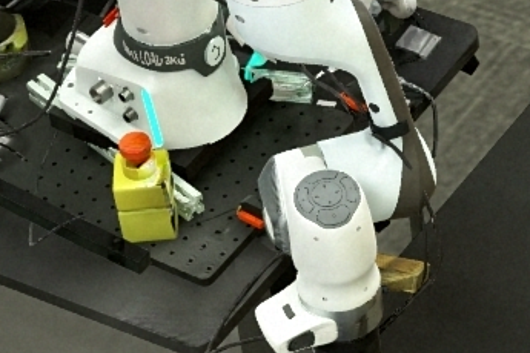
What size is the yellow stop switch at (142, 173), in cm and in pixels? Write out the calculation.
Real size ~ 12.7 cm
Endpoints: (138, 132), (149, 240)
Apparent size = sqrt((149 - 138)**2 + (240 - 132)**2) = 109 px
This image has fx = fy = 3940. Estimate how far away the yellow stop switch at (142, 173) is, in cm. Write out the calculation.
Distance from the camera = focal length * real size / apparent size = 3940 * 12.7 / 109 = 459.1 cm
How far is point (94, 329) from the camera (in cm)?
522.7
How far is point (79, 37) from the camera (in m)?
4.591
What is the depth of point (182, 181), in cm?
444.6
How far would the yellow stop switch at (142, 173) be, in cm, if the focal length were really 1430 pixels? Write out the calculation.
Distance from the camera = focal length * real size / apparent size = 1430 * 12.7 / 109 = 166.6 cm
